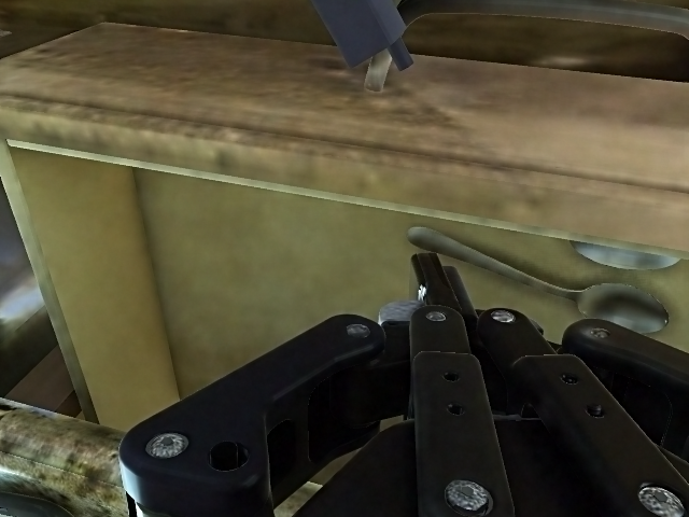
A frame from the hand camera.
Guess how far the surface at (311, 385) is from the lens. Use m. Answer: The surface at (311, 385) lies at roughly 0.113 m from the camera.
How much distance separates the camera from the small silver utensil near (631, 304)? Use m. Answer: The distance between the lens and the small silver utensil near (631, 304) is 0.316 m.
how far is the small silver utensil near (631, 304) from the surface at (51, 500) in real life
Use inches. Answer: distance from the surface at (51, 500) to the small silver utensil near (631, 304) is roughly 12.6 in
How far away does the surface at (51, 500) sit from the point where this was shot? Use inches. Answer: Looking through the camera, the surface at (51, 500) is about 11.8 in away.
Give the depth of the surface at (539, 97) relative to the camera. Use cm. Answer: Measured from the camera, the surface at (539, 97) is 25.4 cm away.
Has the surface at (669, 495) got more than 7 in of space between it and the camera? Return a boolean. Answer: False
